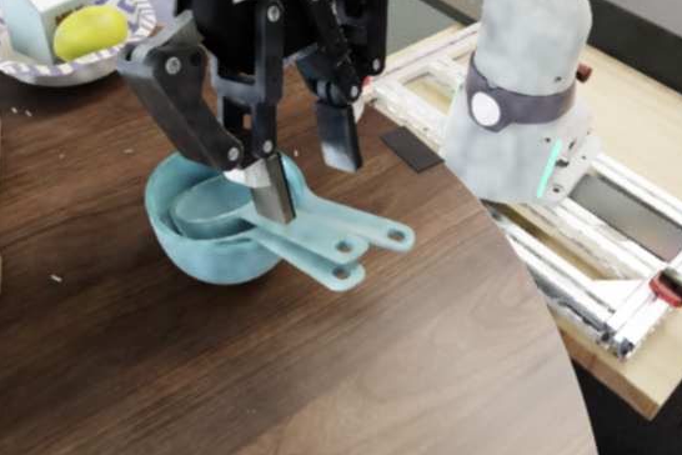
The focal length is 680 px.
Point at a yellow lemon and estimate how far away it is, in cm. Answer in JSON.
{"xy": [90, 30], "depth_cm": 52.0}
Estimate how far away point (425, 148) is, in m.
0.540
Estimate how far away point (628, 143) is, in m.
0.983
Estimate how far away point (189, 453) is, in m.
0.342
